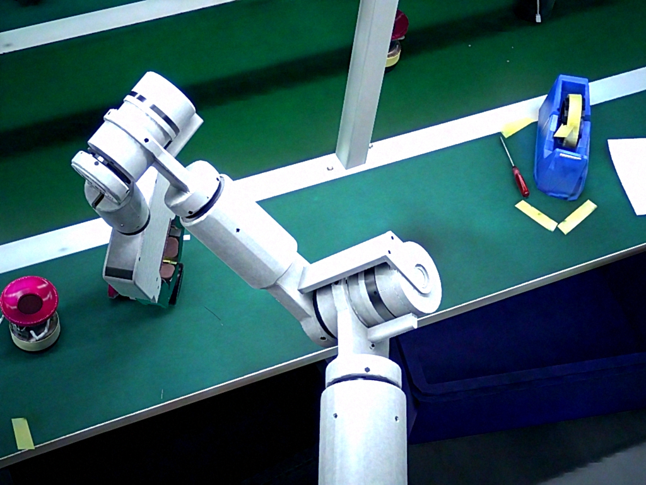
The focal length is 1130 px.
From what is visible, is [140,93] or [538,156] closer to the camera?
[140,93]

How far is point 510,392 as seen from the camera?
225.4 cm

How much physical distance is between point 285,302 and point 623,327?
4.882 ft

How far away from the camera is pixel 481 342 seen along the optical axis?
252.3 centimetres

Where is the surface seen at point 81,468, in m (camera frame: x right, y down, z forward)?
(-0.474, 0.442, 2.213)

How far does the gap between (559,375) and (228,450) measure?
2.253 feet

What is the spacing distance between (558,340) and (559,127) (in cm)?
79.7

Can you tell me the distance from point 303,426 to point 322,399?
1116 millimetres

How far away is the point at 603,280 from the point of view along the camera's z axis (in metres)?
2.65

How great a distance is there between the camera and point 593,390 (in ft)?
7.65

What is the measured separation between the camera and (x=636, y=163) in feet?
6.19

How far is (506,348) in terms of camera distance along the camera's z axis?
2.52 m

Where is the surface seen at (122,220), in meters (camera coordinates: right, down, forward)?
(-0.221, -0.025, 1.248)

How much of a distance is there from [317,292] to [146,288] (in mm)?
230

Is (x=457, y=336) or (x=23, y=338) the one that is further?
(x=457, y=336)

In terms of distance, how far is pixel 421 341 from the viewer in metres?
2.51

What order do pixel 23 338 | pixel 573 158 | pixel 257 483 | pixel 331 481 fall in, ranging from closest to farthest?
1. pixel 331 481
2. pixel 23 338
3. pixel 573 158
4. pixel 257 483

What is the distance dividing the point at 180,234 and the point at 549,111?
2.207 feet

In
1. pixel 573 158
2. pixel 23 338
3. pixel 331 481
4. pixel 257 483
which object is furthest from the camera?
pixel 257 483

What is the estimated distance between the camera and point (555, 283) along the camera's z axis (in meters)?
2.63

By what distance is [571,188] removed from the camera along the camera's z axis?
1813mm

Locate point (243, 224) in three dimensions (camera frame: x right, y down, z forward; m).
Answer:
(-0.086, -0.020, 1.226)

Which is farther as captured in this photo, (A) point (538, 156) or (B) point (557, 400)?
(B) point (557, 400)
